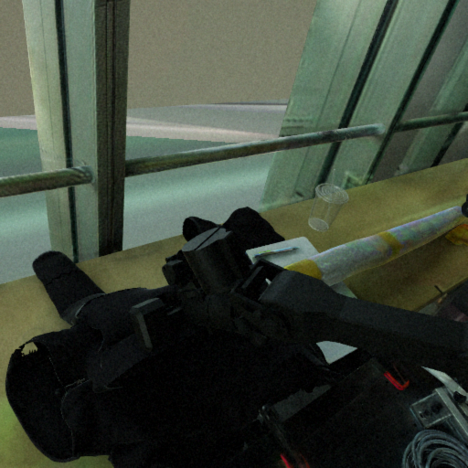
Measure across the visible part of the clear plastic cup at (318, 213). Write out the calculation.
Physical size ≈ 7.0 cm
Edges: (310, 210), (334, 219)
Size in the image = sqrt((334 - 310)^2 + (219 - 210)^2) = 26 px
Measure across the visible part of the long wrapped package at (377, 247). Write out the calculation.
Physical size ≈ 7.5 cm
Edges: (372, 235), (383, 263)
Size in the image = sqrt((383 - 372)^2 + (263 - 235)^2) = 30 px
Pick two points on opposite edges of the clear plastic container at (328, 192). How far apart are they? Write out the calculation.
Physical size ≈ 9.2 cm
Edges: (315, 188), (348, 199)
Size in the image = sqrt((348 - 315)^2 + (199 - 188)^2) = 35 px
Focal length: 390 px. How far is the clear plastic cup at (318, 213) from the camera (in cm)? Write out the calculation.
Depth = focal length * physical size / size in the image = 390 * 7.0 / 26 = 105.0 cm
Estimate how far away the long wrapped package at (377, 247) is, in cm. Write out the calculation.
Depth = focal length * physical size / size in the image = 390 * 7.5 / 30 = 97.5 cm
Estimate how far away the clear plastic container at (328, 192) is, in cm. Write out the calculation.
Depth = focal length * physical size / size in the image = 390 * 9.2 / 35 = 102.5 cm
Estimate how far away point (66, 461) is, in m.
0.48
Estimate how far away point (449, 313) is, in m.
2.03
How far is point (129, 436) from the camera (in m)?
0.51
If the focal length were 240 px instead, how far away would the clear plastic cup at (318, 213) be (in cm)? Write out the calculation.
Depth = focal length * physical size / size in the image = 240 * 7.0 / 26 = 64.6 cm
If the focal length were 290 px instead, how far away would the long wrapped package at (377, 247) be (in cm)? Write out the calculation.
Depth = focal length * physical size / size in the image = 290 * 7.5 / 30 = 72.5 cm
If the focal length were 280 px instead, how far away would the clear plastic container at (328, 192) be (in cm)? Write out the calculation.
Depth = focal length * physical size / size in the image = 280 * 9.2 / 35 = 73.6 cm
